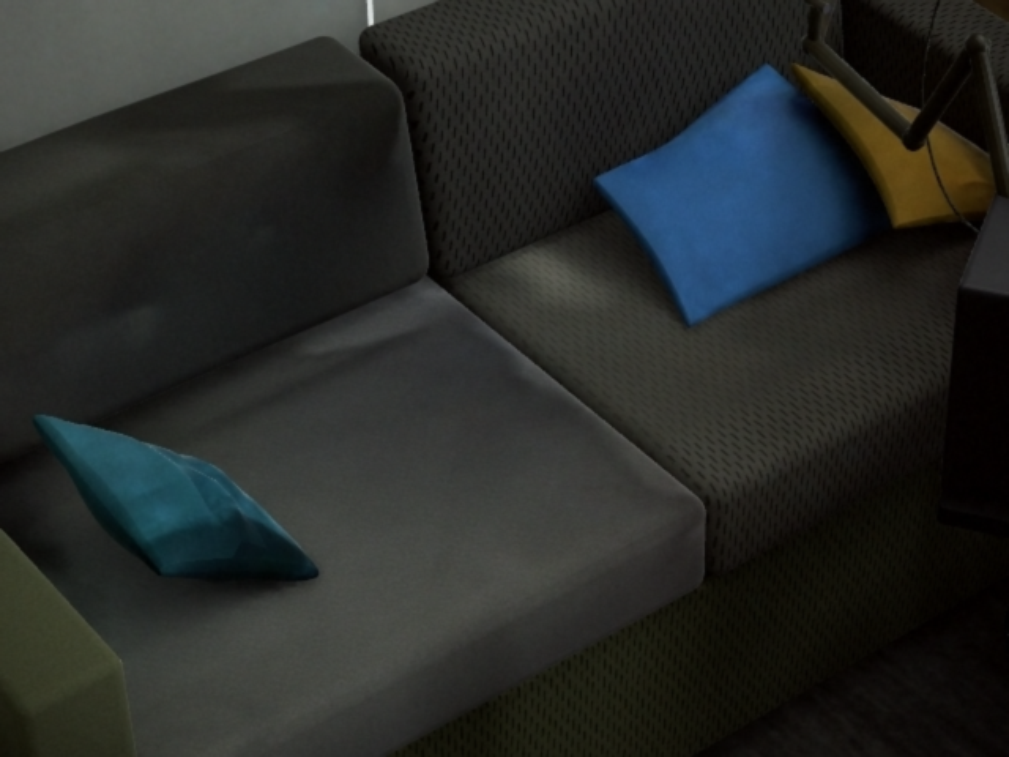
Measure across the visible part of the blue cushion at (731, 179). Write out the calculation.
Physical size ~ 24.1 cm
Endpoints: (693, 121), (795, 275)
Size in pixels = sqrt((795 - 693)**2 + (275 - 121)**2) = 185 px
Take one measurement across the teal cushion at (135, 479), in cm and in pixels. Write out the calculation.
Physical size ~ 27.8 cm
Endpoints: (60, 419), (261, 580)
Size in pixels = sqrt((261 - 60)**2 + (580 - 419)**2) = 258 px
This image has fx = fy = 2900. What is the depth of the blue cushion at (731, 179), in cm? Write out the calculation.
Distance = focal length * physical size / size in pixels = 2900 * 24.1 / 185 = 377.8 cm
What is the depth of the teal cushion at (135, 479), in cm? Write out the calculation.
Distance = focal length * physical size / size in pixels = 2900 * 27.8 / 258 = 312.5 cm
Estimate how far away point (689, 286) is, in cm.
351.5
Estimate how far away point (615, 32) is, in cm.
357.2
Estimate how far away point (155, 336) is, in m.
3.333
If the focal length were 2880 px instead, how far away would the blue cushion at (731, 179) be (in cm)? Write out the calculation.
Distance = focal length * physical size / size in pixels = 2880 * 24.1 / 185 = 375.2 cm
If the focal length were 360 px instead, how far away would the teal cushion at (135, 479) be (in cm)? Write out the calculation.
Distance = focal length * physical size / size in pixels = 360 * 27.8 / 258 = 38.8 cm
